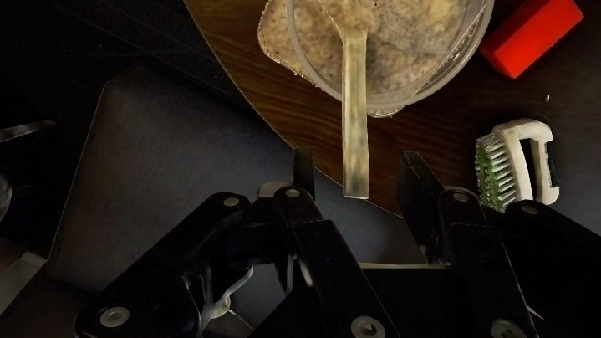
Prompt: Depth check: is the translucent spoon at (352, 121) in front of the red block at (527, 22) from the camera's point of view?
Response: yes

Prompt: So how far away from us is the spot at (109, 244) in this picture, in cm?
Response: 125.0

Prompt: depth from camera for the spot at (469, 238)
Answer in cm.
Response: 9.7

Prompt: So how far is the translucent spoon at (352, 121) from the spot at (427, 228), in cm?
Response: 6.5

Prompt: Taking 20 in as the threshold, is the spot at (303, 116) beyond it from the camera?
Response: no

